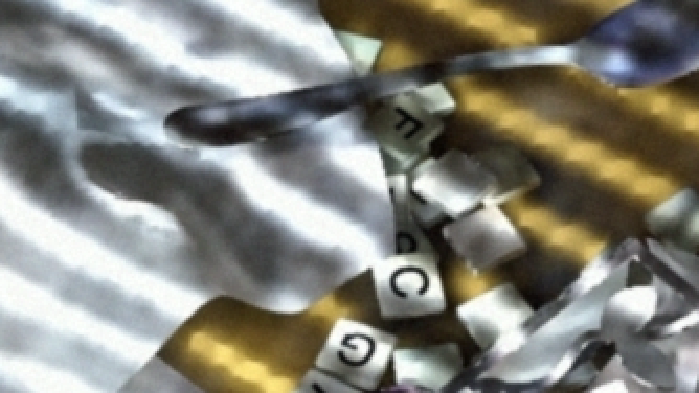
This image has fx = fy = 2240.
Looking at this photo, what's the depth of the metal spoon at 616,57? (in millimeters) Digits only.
706

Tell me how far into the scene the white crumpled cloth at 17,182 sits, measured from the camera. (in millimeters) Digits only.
654

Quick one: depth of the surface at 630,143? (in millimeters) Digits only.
686

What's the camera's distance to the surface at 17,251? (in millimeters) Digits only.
643

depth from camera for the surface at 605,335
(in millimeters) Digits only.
586

